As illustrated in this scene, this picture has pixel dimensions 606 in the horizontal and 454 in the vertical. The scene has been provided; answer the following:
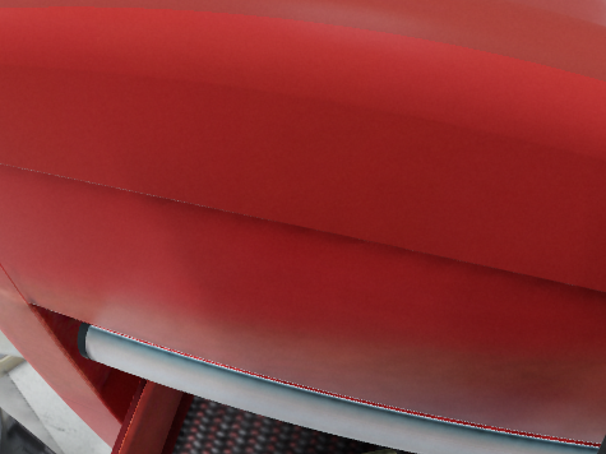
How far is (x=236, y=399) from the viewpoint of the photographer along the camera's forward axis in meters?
0.101

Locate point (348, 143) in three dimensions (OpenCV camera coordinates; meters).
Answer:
(0.004, -0.008, 0.050)

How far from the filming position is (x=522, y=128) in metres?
0.043

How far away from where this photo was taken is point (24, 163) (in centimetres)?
6.8

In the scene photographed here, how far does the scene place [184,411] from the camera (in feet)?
0.575

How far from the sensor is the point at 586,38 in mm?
40

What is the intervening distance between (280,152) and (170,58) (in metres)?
0.015

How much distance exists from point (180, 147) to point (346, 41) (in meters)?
0.023

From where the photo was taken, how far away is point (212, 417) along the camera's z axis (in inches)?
6.84

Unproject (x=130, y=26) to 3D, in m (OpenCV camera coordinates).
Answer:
(-0.017, -0.020, 0.048)

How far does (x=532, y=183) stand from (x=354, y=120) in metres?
0.018

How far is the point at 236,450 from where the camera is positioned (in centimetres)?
16.6

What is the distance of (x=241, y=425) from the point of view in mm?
172

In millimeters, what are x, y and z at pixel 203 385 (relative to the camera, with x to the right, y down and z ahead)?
(-20, 32, 102)

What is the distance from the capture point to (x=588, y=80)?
40mm

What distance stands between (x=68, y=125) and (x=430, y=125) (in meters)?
0.043
